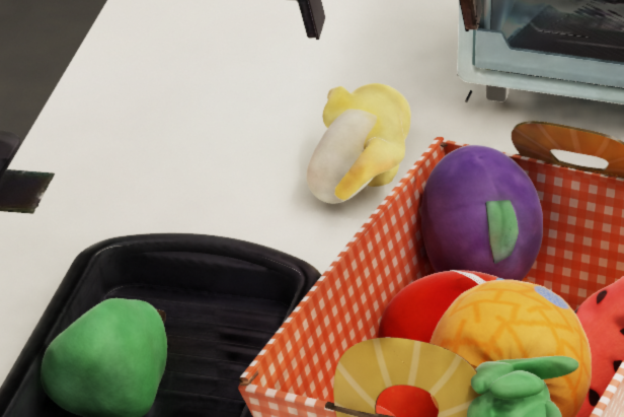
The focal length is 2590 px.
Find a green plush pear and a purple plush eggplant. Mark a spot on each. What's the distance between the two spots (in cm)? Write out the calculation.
Green plush pear: at (100, 357), depth ~ 142.7 cm
Purple plush eggplant: at (487, 197), depth ~ 146.1 cm
Gap across the image ~ 23.4 cm
Depth gap = 146.1 - 142.7 = 3.4 cm
Distance = sqrt(gap across the image**2 + depth gap**2) = sqrt(23.4**2 + 3.4**2) = 23.6 cm
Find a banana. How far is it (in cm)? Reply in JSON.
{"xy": [381, 111], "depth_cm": 166.3}
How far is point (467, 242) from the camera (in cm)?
145.8
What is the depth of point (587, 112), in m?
1.745
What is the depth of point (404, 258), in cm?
148.1
